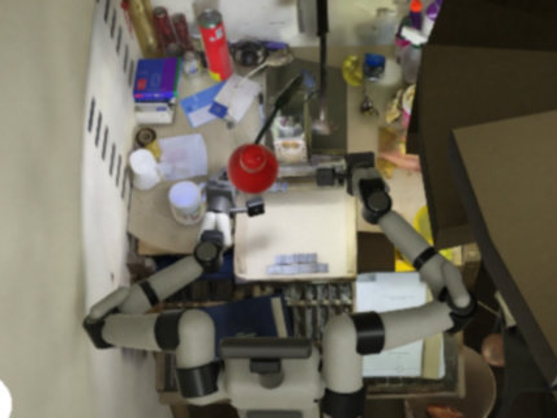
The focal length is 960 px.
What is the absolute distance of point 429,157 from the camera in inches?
52.32

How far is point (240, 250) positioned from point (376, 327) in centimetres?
63.7

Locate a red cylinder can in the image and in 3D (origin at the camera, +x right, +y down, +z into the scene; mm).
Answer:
[210,35], at (-188, -480, 2659)

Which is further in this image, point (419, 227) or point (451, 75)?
point (419, 227)

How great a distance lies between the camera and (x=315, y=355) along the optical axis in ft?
6.447

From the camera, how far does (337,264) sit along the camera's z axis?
2414mm

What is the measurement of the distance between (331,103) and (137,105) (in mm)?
557

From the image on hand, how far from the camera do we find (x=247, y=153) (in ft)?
6.743

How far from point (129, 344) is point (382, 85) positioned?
116.9cm

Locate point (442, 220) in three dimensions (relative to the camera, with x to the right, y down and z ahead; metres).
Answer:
(0.221, 0.015, 1.284)

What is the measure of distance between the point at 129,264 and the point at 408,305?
2.595ft

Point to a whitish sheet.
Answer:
(187, 152)

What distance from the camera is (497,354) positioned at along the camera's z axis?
2774 mm

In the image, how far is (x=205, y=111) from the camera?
2.795 m

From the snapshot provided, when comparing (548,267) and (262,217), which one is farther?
(262,217)

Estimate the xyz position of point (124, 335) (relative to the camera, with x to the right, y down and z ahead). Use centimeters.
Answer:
(-32.9, 26.9, 204.7)

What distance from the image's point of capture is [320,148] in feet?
8.762

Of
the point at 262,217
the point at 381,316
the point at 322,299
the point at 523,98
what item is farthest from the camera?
the point at 322,299

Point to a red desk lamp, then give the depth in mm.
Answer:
[257, 160], 2055 mm

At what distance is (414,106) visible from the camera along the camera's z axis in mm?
1591
